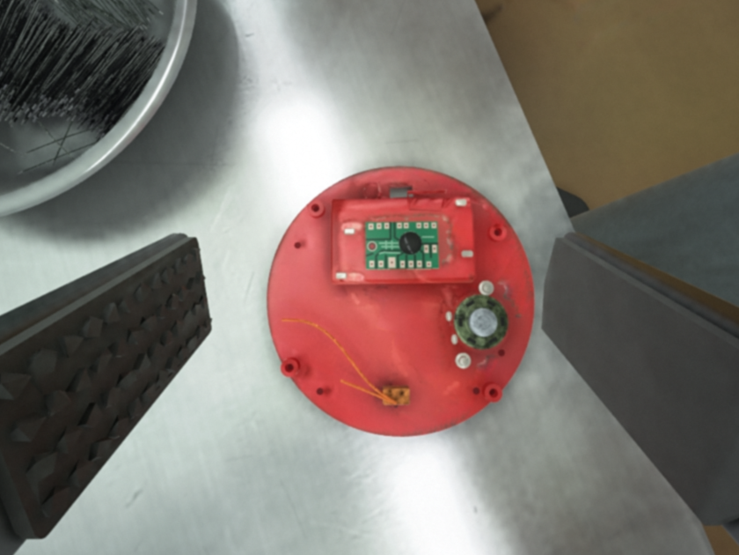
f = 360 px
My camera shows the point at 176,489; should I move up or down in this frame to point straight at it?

Down

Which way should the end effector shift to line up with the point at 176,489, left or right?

Left

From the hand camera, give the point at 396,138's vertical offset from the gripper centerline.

31 millimetres up

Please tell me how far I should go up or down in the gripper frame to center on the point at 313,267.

27 millimetres down

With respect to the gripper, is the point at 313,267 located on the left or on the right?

Left

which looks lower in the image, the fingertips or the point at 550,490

The point at 550,490

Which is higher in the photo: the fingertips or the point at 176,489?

The fingertips

